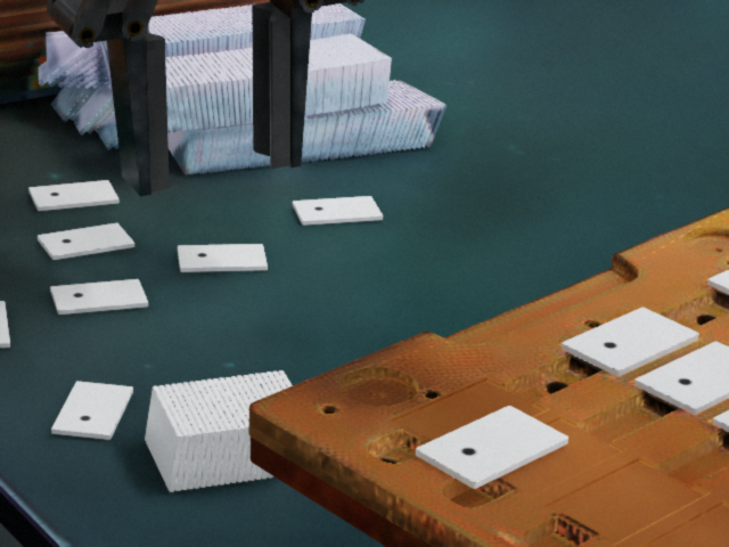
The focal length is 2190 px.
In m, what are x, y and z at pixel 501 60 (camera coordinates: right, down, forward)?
(0.070, -0.108, 1.108)

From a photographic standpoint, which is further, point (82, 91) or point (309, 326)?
point (82, 91)

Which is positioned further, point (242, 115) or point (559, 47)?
point (559, 47)

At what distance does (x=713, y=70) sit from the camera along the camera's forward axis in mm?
1108

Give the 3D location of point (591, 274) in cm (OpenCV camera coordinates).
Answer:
(9.2, 0.0, 88.9)

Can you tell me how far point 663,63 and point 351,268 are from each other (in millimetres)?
297

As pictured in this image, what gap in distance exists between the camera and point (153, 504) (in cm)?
72.0

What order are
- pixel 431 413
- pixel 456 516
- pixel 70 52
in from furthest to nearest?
pixel 70 52
pixel 431 413
pixel 456 516

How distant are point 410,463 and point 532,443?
0.105ft

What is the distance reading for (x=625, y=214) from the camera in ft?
3.096

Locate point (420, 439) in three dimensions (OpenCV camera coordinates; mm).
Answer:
(14, 42, 559)

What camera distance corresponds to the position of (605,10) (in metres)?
1.184

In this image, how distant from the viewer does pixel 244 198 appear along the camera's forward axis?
0.942 metres

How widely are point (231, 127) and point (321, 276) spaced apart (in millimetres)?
112

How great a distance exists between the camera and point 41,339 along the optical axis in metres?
0.820

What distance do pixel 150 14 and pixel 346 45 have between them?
0.212 metres

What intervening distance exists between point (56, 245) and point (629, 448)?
38.6 centimetres

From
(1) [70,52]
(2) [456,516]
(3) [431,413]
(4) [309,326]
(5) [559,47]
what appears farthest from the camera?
(5) [559,47]

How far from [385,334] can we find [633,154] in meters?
0.220

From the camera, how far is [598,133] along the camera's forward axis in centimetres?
102.5

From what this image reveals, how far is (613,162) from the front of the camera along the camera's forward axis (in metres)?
0.995

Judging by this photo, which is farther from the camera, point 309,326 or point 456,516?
point 309,326

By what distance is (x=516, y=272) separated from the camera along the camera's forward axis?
0.888 m
